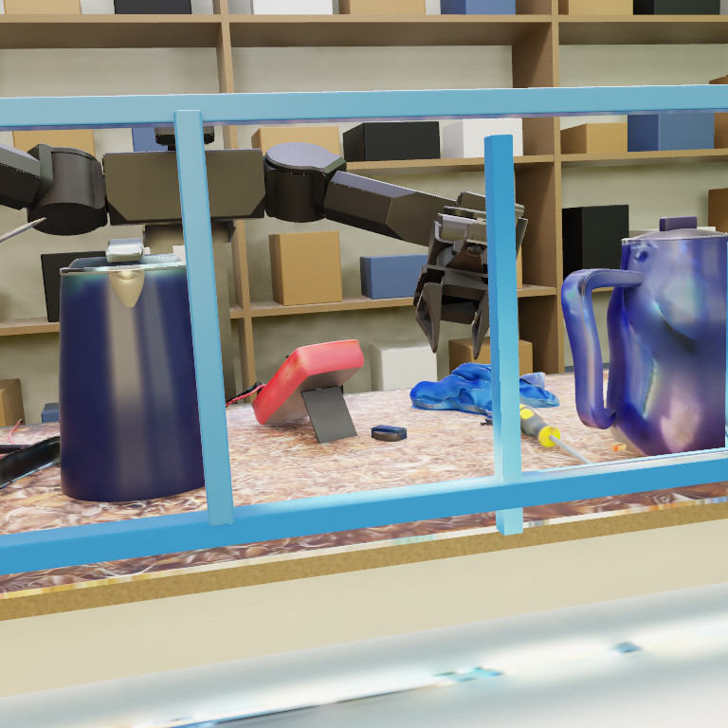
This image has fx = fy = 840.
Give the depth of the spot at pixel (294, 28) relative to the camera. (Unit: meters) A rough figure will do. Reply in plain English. Looking through the camera, the spot at pixel (294, 28) is about 2.61 m away.
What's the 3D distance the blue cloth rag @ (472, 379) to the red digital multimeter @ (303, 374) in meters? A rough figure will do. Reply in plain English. The straight-line distance between the blue cloth rag @ (472, 379) and the red digital multimeter @ (303, 374) is 0.27 m.
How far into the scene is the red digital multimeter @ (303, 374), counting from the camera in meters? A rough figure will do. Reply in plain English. The picture puts the red digital multimeter @ (303, 374) at a depth of 0.94 m.
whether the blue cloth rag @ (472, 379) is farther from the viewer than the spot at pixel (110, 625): Yes.
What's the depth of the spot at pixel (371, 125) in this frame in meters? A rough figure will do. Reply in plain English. The spot at pixel (371, 125) appears at a camera distance of 2.65 m.
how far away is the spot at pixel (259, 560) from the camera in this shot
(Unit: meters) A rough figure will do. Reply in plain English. Relative to the camera, the spot at pixel (259, 560) sits at a depth of 0.63 m.
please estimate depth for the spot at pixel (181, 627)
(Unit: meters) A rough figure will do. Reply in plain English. From the viewpoint of this photo, the spot at pixel (181, 627) is 0.63 m away.
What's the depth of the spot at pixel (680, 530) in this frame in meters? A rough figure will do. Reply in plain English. In camera coordinates, the spot at pixel (680, 530) has a depth of 0.71 m.
